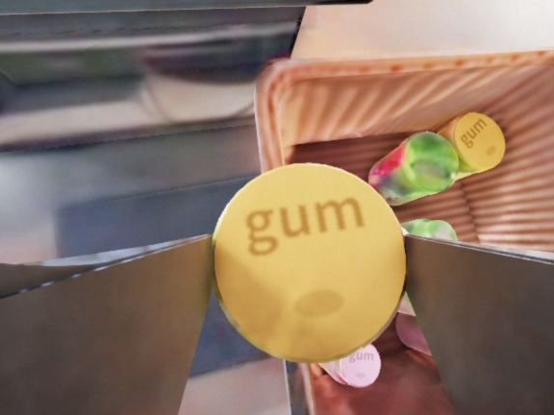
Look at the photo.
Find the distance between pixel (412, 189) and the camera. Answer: Approx. 0.321m
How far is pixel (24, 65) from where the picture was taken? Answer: Approx. 0.313m
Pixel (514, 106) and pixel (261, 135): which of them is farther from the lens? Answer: Pixel (514, 106)
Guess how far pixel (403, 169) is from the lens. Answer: Approx. 0.312m
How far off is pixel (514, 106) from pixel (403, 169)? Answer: Approx. 0.143m
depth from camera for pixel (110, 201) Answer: Approx. 0.351m
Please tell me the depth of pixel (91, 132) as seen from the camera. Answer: Approx. 0.340m
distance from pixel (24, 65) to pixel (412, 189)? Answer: Approx. 0.404m
